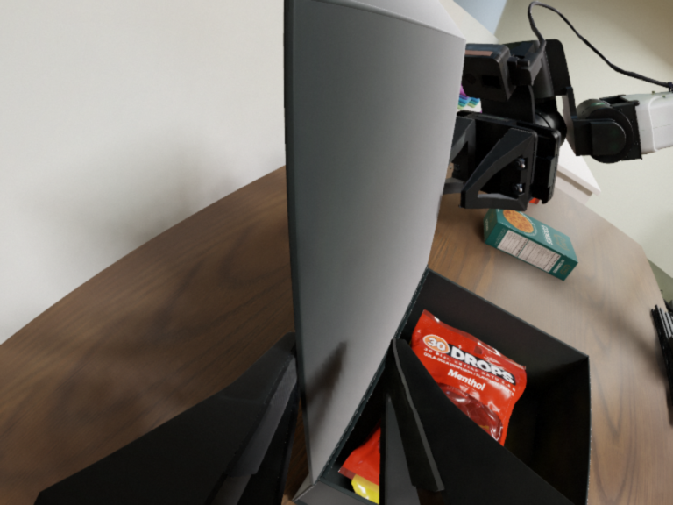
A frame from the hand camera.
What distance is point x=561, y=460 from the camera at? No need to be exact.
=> The estimated depth of point x=561, y=460 from the camera is 8 inches.
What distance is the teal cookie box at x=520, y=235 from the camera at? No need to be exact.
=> The estimated depth of the teal cookie box at x=520, y=235 from the camera is 18 inches.
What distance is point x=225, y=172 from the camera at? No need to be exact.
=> The estimated depth of point x=225, y=172 from the camera is 20 inches.
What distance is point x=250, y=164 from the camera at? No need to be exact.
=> The estimated depth of point x=250, y=164 from the camera is 22 inches.
